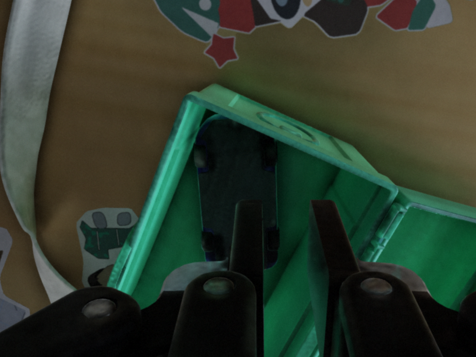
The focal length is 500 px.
| fingertip distance (the tote bag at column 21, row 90) (metres) | 0.13 |
| pixel column 64, row 36 forward offset from the jaw tips along the tool axis (metres) | 0.10 |
| pixel column 143, row 301 position wrt fingertips (metres; count left and up and forward as positive) | [0.07, -0.09, 0.10] |
| gripper-frame up/down to pixel column 64, row 36 (metres; count up as positive) | 0.04 |
